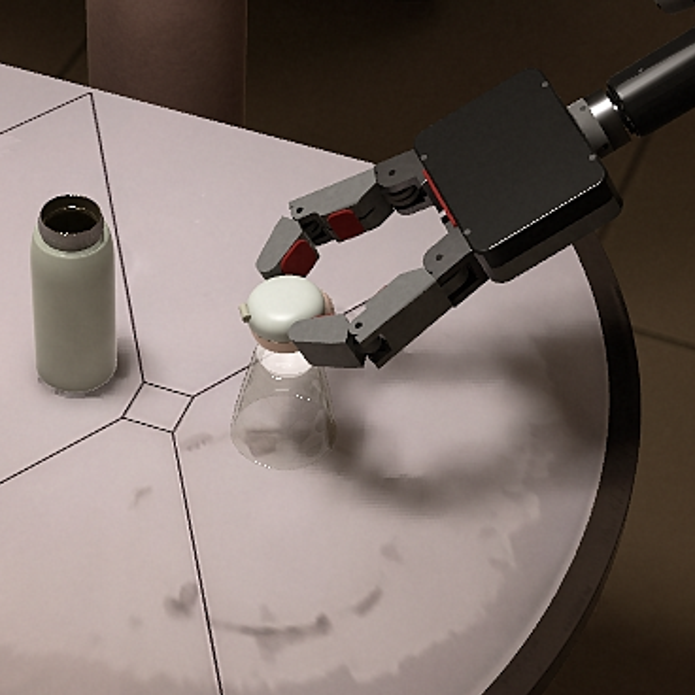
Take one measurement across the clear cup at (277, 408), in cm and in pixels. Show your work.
Physical size ≈ 8.0 cm
Endpoints: (236, 400), (336, 420)
Size in pixels = √((336 - 236)² + (420 - 400)²) = 102 px
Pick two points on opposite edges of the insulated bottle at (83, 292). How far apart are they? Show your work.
Physical size ≈ 6.4 cm
Endpoints: (32, 294), (114, 292)
Size in pixels = √((114 - 32)² + (294 - 292)²) = 82 px
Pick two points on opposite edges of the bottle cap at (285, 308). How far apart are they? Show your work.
Physical size ≈ 6.0 cm
Endpoints: (257, 339), (311, 282)
Size in pixels = √((311 - 257)² + (339 - 282)²) = 79 px
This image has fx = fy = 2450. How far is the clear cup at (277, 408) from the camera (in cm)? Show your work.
Distance from the camera = focal length × physical size / size in pixels = 2450 × 8.0 / 102 = 192.2 cm
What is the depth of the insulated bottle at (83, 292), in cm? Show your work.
Distance from the camera = focal length × physical size / size in pixels = 2450 × 6.4 / 82 = 191.2 cm
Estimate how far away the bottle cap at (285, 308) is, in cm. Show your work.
Distance from the camera = focal length × physical size / size in pixels = 2450 × 6.0 / 79 = 186.1 cm
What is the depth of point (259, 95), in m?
3.447
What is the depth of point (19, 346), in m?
2.004
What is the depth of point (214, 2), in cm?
230.9
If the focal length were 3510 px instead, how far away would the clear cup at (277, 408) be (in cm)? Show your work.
Distance from the camera = focal length × physical size / size in pixels = 3510 × 8.0 / 102 = 275.3 cm
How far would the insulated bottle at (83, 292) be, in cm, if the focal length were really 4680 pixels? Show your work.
Distance from the camera = focal length × physical size / size in pixels = 4680 × 6.4 / 82 = 365.3 cm
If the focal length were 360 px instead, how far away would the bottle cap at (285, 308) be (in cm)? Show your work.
Distance from the camera = focal length × physical size / size in pixels = 360 × 6.0 / 79 = 27.3 cm
